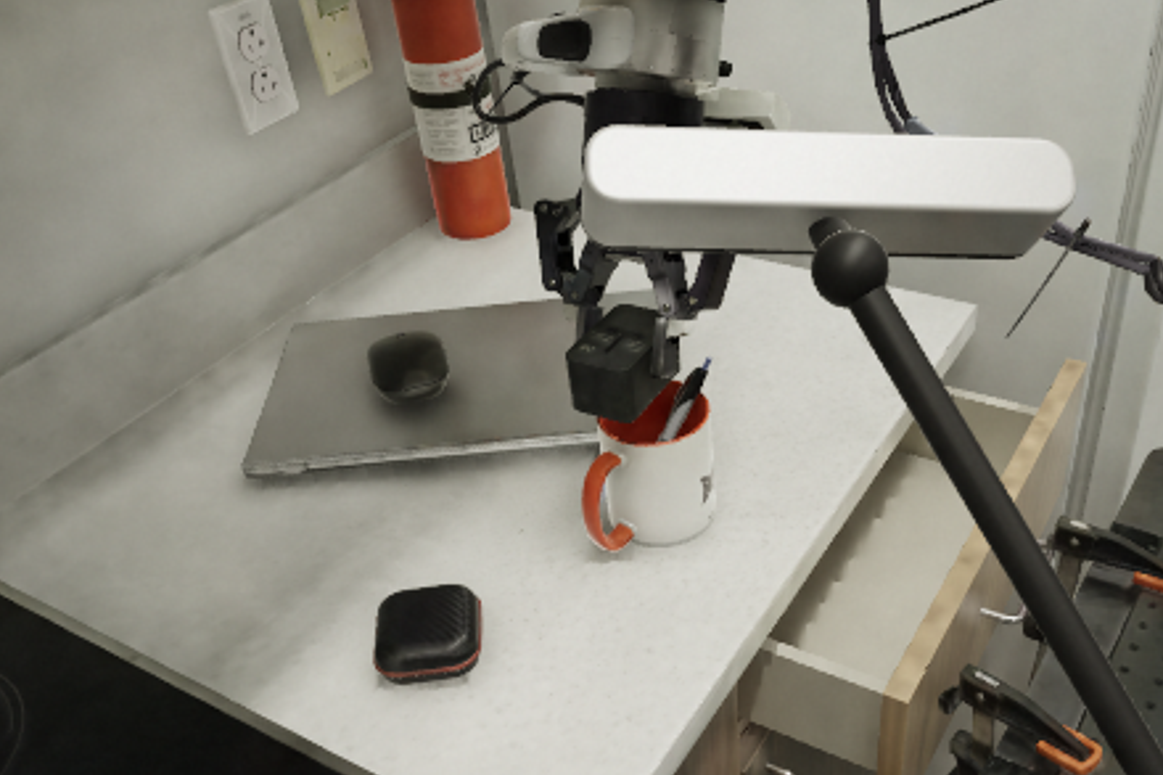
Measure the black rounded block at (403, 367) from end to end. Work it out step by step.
True size ≈ 6.7 cm
Endpoints: (370, 376), (446, 357)
Size in pixels = √((446 − 370)² + (376 − 357)²) = 78 px
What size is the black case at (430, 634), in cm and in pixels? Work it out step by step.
True size ≈ 7.1 cm
Endpoints: (375, 634), (483, 634)
Size in pixels = 483 − 375 = 108 px
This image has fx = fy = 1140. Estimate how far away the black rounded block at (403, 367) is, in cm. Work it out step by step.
Depth = focal length × true size / size in pixels = 1140 × 6.7 / 78 = 97.9 cm
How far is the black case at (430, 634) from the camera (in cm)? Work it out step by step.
Depth = focal length × true size / size in pixels = 1140 × 7.1 / 108 = 74.9 cm
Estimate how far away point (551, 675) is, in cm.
76.1
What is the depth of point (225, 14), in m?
1.017
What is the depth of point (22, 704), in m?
0.770
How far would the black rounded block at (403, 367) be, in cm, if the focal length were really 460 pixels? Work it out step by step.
Depth = focal length × true size / size in pixels = 460 × 6.7 / 78 = 39.5 cm
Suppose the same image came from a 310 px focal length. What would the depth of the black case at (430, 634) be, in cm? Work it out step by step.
Depth = focal length × true size / size in pixels = 310 × 7.1 / 108 = 20.4 cm
